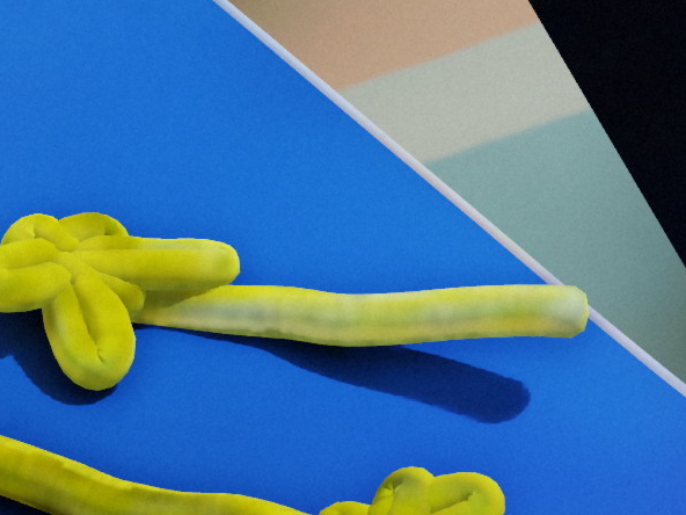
Q: Find the distance between pixel 568,333 and the camera.
A. 72 millimeters
B. 536 millimeters
C. 275 millimeters
D. 141 millimeters
A: B. 536 millimeters
Q: Find the distance between pixel 677,456 and the camera.
A. 335 millimeters
B. 538 millimeters
A: B. 538 millimeters
Q: Find the distance between pixel 395,179 and the camera.
A. 360 millimeters
B. 572 millimeters
A: B. 572 millimeters
Q: Find the distance between pixel 300,243 and the camera.
A. 365 millimeters
B. 561 millimeters
A: B. 561 millimeters
Q: Find the distance between pixel 167,102 and the camera.
A. 2494 millimeters
B. 1202 millimeters
C. 580 millimeters
D. 279 millimeters
A: C. 580 millimeters
Q: Find the distance between pixel 217,160 and the camera.
A. 572 millimeters
B. 281 millimeters
A: A. 572 millimeters
Q: 1000 millimeters: is pixel 352,444 farther than that from the camera?
A. Yes
B. No
A: B. No
Q: I need the actual distance from pixel 167,102 to pixel 217,160, not the on-screen one.
A: 15 millimeters.
